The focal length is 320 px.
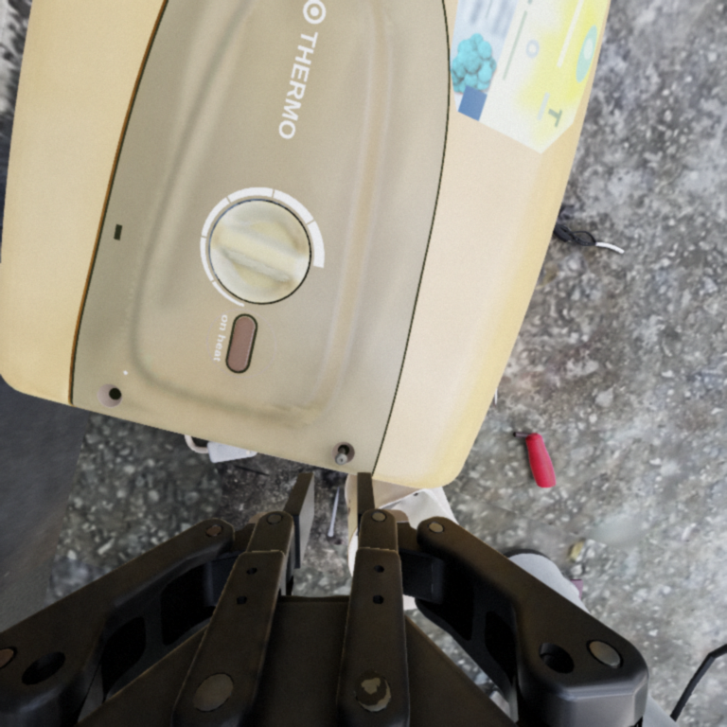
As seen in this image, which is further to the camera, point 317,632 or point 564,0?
point 564,0

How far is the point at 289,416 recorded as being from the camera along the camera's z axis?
18.5cm

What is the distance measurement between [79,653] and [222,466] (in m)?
0.534

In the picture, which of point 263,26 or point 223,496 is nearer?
point 263,26

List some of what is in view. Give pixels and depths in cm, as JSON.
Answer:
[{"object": "black white cable", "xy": [566, 237], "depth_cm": 51.5}, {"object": "yellow heater", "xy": [509, 220], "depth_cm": 18.3}]

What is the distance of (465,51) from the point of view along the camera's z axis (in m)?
0.169

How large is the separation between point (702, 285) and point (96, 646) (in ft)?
2.672

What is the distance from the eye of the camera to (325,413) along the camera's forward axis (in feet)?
0.621

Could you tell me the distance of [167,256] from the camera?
0.168m

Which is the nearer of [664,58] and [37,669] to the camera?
[37,669]

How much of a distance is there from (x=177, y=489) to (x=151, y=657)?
0.556 metres

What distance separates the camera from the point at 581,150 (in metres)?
0.513

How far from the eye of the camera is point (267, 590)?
0.236 ft

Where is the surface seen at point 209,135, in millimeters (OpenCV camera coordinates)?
(-78, -115, 162)

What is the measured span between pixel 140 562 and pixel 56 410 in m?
0.546

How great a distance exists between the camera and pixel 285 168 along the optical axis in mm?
164

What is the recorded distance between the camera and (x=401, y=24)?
165mm

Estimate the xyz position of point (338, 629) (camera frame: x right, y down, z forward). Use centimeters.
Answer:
(-0.5, 5.8, 7.0)
